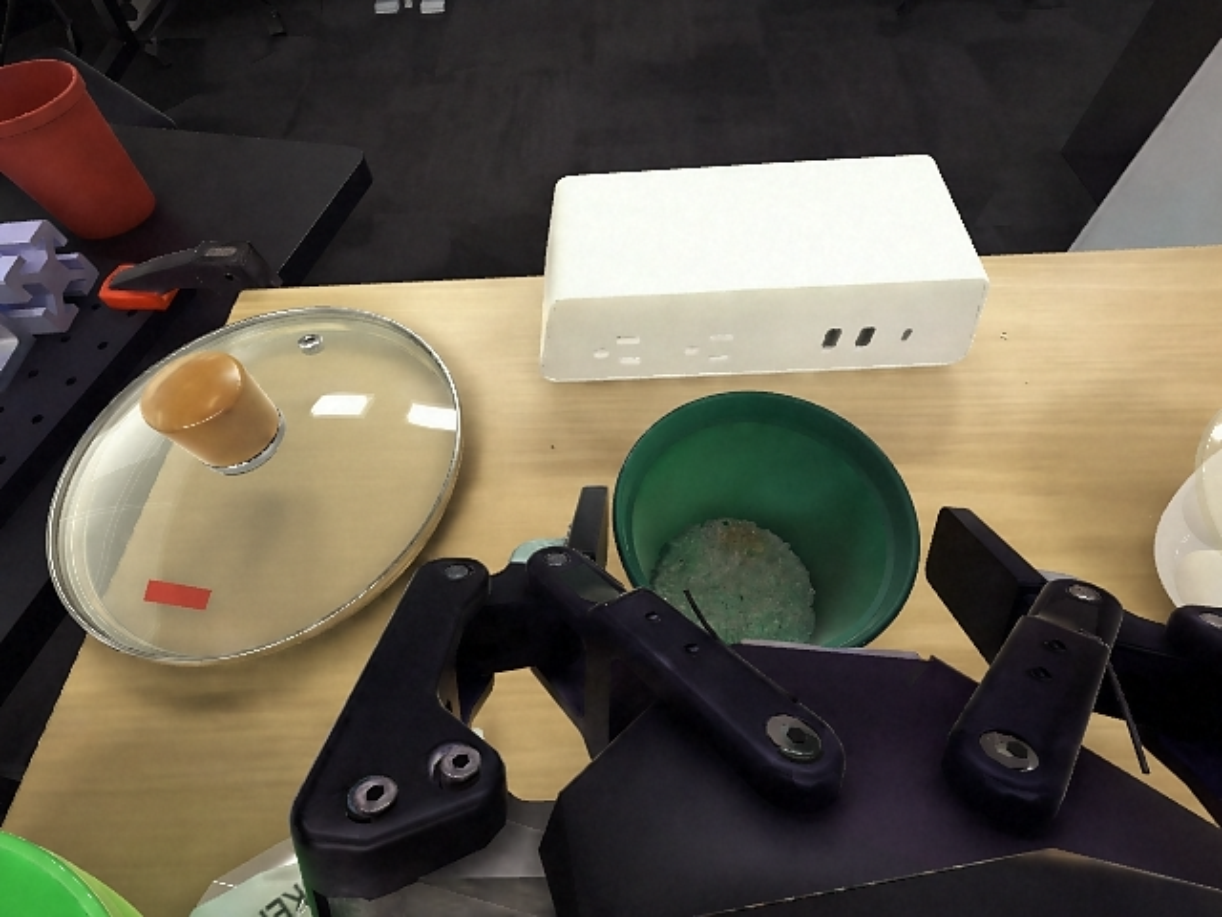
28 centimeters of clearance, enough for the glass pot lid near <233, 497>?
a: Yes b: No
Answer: a
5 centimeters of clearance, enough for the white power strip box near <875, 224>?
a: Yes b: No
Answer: b
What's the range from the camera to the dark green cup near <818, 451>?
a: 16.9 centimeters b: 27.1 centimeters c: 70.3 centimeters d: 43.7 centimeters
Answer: a
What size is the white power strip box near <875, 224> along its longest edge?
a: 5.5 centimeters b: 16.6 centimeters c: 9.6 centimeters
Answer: b
